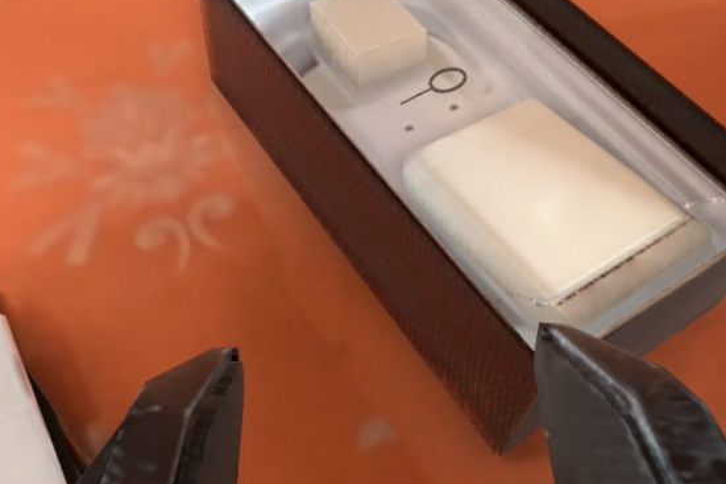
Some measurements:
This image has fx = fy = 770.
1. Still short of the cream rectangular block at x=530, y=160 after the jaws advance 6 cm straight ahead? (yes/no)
yes
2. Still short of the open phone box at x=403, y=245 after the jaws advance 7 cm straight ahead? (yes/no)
yes
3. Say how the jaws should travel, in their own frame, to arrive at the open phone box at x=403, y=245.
right by 1.3 cm / down by 4.2 cm / forward by 10.7 cm
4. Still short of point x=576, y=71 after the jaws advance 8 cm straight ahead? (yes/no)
yes
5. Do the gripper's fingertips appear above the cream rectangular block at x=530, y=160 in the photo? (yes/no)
no
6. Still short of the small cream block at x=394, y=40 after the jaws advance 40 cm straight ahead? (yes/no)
no
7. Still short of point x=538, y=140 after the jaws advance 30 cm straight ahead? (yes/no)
no
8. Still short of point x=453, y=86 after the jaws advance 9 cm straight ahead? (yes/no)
yes
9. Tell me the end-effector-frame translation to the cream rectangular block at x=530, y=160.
right by 5.3 cm / down by 2.7 cm / forward by 13.6 cm
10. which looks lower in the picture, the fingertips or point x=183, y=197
the fingertips
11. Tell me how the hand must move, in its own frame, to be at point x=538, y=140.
right by 5.7 cm / down by 2.3 cm / forward by 14.3 cm
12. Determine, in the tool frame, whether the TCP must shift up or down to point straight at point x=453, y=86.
down
